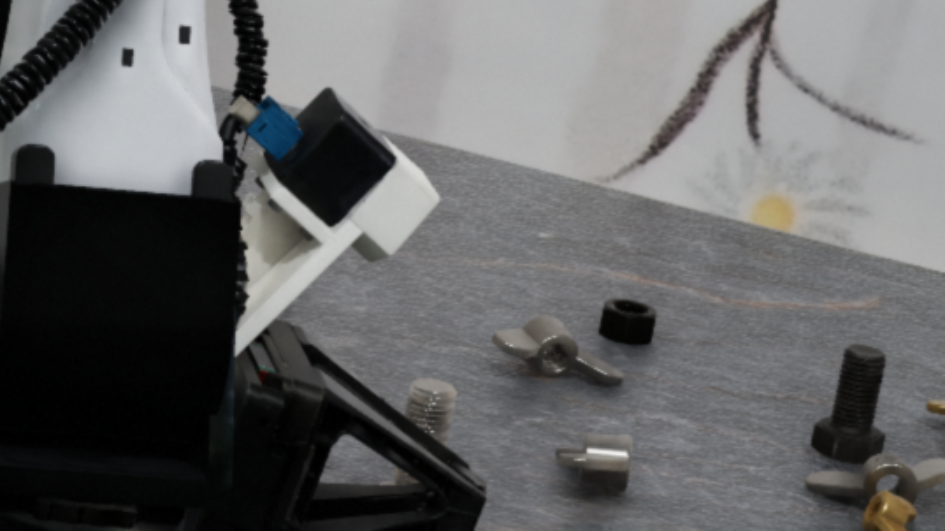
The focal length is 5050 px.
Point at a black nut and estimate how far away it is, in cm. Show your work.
Location: (640, 326)
Edge pixels: (600, 316), (653, 327)
Apparent size = √((653 − 600)² + (327 − 316)²) = 54 px
True size ≈ 2.1 cm
Depth = focal length × true size / apparent size = 5050 × 2.1 / 54 = 196.4 cm
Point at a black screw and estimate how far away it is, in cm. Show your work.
Location: (854, 435)
Edge pixels: (843, 462), (866, 344)
Apparent size = √((866 − 843)² + (462 − 344)²) = 120 px
True size ≈ 4.4 cm
Depth = focal length × true size / apparent size = 5050 × 4.4 / 120 = 185.2 cm
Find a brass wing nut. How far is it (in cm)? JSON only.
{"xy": [886, 517], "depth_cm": 177.4}
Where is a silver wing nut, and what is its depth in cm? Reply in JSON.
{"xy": [930, 479], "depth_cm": 180.9}
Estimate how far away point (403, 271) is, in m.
2.000
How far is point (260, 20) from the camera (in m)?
1.622
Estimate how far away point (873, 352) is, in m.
1.859
